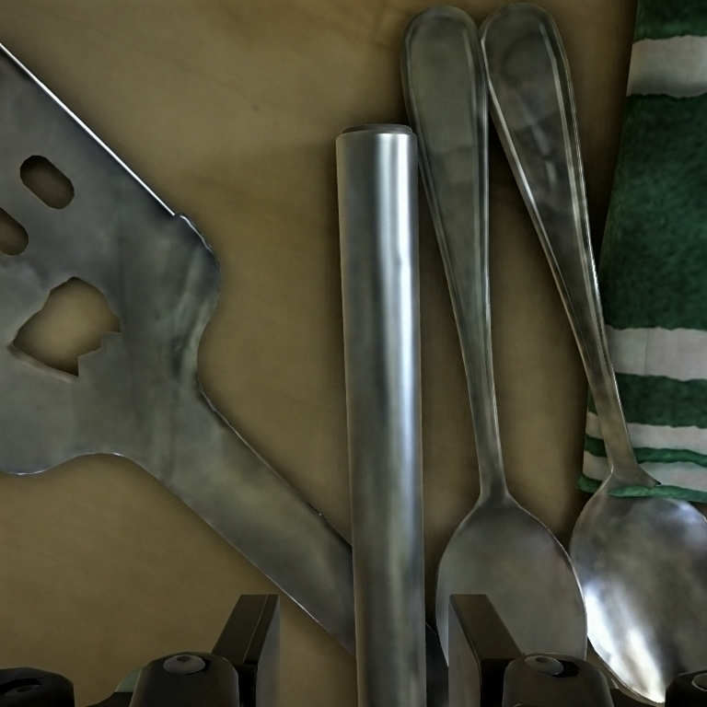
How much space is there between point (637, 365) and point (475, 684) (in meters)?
0.110

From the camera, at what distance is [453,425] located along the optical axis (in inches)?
8.45

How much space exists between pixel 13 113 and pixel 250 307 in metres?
0.073

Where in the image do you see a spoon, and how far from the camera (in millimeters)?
(457,126), 189 millimeters

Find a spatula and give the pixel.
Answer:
[399, 654]

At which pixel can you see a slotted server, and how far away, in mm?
[152,373], 208 mm

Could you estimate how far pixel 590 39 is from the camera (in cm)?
19.1

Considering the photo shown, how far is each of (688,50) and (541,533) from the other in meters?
0.124

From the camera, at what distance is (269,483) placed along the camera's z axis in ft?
0.705

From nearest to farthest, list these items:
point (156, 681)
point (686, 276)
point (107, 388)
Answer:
point (156, 681)
point (686, 276)
point (107, 388)

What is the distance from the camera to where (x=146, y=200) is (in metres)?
0.197

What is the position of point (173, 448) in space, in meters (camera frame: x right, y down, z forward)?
(-0.049, 0.026, 0.212)

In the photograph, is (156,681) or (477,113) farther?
(477,113)

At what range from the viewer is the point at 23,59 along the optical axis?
0.193m

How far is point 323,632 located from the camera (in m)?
0.230

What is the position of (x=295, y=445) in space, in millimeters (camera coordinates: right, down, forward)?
(-16, 25, 216)

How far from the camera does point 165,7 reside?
0.190m

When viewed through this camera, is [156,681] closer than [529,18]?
Yes

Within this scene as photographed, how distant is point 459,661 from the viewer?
0.402 ft

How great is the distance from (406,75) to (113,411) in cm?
11.5
